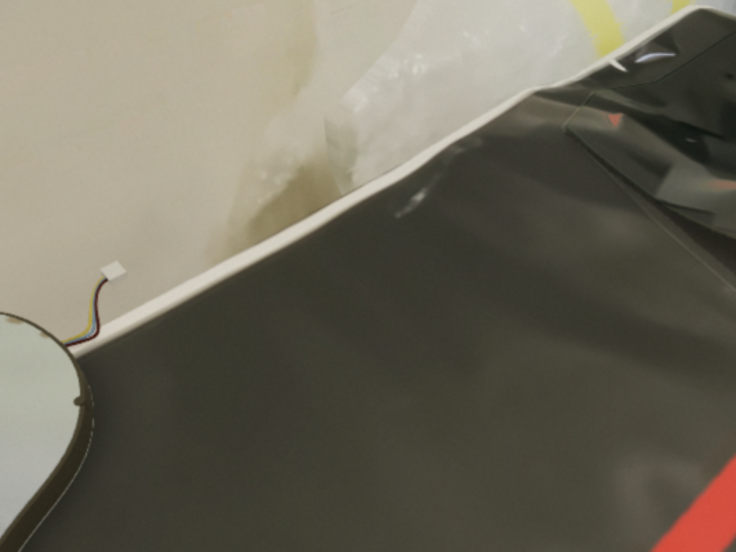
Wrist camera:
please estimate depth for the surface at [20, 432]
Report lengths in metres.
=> 0.165
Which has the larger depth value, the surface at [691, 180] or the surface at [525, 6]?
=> surface at [525, 6]
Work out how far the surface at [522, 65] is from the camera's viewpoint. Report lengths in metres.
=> 0.321
